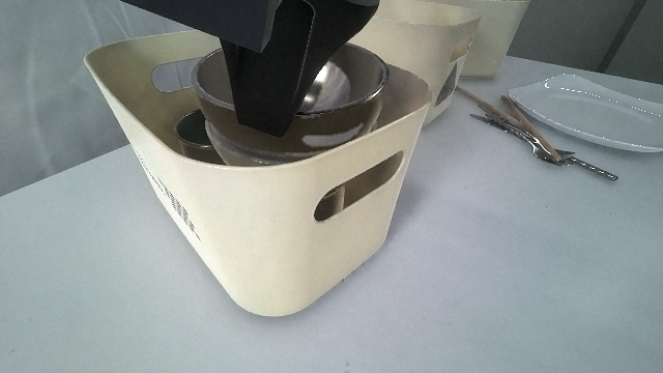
Operator: how far between the brown wooden chopstick @ 544,143 and the white plate @ 600,106
Spell it out.
Robot: two hundred sixty millimetres
Operator: how far between pixel 203,319 and pixel 323,167
Spell it out.
Robot: one hundred sixty-one millimetres
Operator: how far between pixel 551,244 and pixel 64,338
Spell it out.
Robot: four hundred five millimetres
Operator: how far between pixel 121,255 and pixel 175,132
Spell it out.
Robot: one hundred sixteen millimetres
Operator: depth of the brown wooden chopstick @ 544,143
Spell it out.
Robot: four hundred three millimetres
